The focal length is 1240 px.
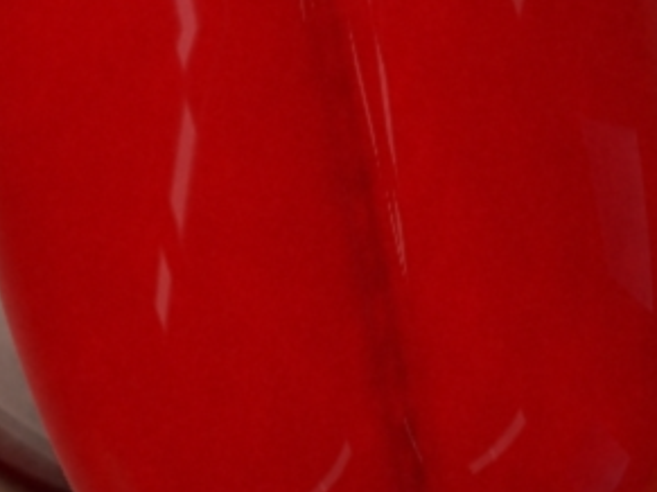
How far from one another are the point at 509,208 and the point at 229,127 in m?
0.01

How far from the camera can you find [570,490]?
62mm

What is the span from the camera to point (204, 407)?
0.06 m

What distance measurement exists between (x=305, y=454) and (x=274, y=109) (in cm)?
1.7

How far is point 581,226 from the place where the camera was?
6.0 cm

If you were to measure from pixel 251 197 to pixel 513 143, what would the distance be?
0.01 metres

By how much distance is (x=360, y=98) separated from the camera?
0.192ft

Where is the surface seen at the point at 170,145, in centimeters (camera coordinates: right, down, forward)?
(-0.7, -0.5, 5.8)

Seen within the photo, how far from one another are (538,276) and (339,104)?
1.2cm

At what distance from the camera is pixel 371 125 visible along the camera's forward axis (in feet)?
0.19

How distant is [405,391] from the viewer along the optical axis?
0.06 m

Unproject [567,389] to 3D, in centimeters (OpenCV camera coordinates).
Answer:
(1.2, 0.7, 6.0)

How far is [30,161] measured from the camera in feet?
0.20

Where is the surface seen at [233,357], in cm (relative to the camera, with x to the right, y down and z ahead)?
(-0.5, 0.5, 5.9)

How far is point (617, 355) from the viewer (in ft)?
0.20

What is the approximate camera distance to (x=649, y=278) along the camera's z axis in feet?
0.20
